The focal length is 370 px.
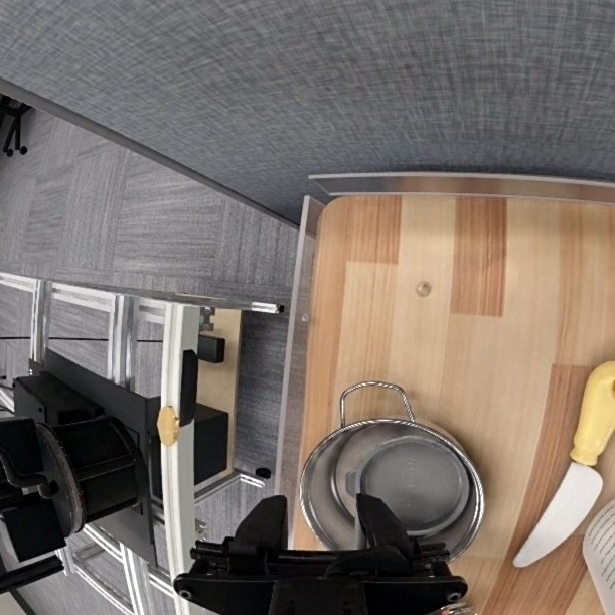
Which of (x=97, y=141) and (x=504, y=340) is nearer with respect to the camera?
(x=504, y=340)

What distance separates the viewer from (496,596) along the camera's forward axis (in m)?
0.16

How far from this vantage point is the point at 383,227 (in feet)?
0.66

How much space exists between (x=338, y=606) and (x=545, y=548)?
15.1 centimetres

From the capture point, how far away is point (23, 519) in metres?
0.18

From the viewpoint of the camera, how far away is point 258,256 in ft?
3.09

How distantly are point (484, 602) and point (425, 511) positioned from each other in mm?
89

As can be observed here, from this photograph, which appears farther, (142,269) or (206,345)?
(142,269)

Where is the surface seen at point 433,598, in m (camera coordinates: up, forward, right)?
(-0.101, 0.093, 0.041)

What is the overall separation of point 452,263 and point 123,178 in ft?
4.52

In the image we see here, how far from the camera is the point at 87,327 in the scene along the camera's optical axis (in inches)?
50.21

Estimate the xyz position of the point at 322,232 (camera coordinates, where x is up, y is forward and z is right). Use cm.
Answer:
(4.5, 21.6, 0.9)

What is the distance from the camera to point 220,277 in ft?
3.25

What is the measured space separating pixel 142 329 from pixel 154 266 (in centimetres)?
21.2

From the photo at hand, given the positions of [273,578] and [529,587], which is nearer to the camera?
[273,578]

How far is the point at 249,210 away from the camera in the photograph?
0.96 meters

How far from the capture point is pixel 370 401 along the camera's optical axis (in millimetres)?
201
